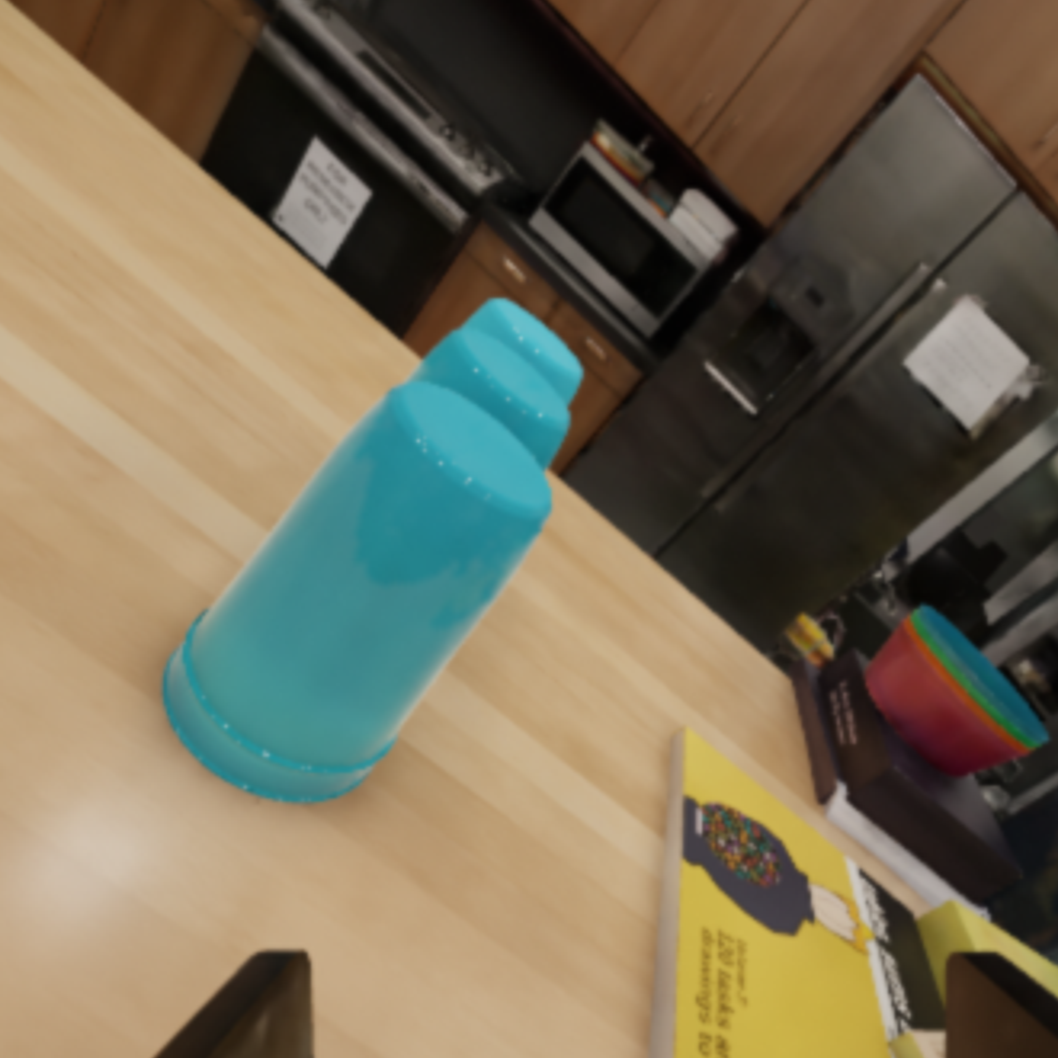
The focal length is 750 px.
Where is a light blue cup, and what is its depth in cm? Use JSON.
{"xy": [335, 617], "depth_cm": 19.4}
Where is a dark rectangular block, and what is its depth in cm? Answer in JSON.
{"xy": [957, 848], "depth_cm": 49.5}
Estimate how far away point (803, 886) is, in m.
0.39
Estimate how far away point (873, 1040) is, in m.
0.33
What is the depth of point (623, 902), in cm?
30.2
